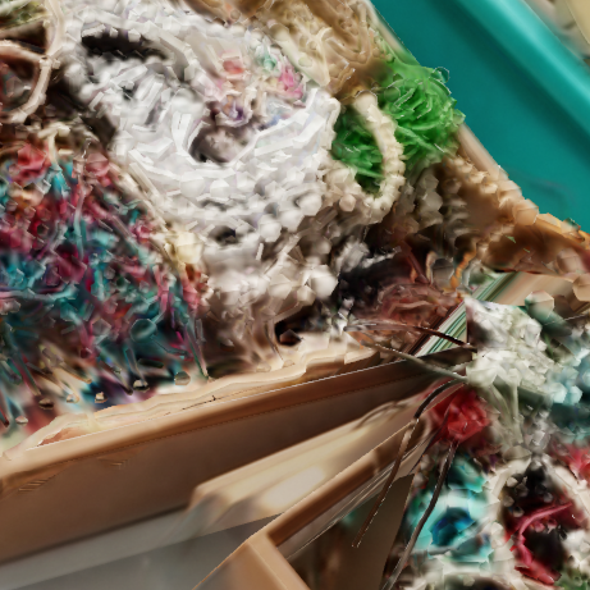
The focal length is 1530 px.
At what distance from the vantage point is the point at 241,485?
41.4cm

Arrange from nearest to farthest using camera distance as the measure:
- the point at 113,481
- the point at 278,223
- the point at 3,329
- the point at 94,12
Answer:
the point at 113,481, the point at 3,329, the point at 278,223, the point at 94,12

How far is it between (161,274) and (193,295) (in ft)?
0.038

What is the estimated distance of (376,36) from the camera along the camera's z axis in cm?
50.0

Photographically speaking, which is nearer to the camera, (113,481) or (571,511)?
(113,481)

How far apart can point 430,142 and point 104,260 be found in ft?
0.399

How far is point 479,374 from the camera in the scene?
417 mm

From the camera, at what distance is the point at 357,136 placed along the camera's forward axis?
46.0 centimetres

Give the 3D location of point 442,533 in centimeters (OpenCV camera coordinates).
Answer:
(3.8, 6.2, 40.3)

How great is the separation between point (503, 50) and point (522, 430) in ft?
0.498

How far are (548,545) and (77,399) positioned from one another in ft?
0.418

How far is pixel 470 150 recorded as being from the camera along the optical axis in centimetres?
49.1

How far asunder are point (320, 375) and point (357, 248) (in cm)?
5.9

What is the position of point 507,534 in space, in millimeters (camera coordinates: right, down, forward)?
(55, 62, 400)

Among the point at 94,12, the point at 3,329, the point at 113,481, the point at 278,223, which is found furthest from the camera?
the point at 94,12

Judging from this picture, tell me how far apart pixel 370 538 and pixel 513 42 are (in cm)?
17.3

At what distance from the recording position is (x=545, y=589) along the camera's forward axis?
39.0 cm

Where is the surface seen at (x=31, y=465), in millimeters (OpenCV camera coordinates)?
(-59, 38, 341)

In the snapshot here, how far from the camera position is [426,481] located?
0.411m

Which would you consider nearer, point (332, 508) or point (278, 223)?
point (332, 508)

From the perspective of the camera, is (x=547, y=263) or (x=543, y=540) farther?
(x=547, y=263)

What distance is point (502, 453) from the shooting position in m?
0.416

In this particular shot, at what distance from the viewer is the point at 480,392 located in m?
0.421
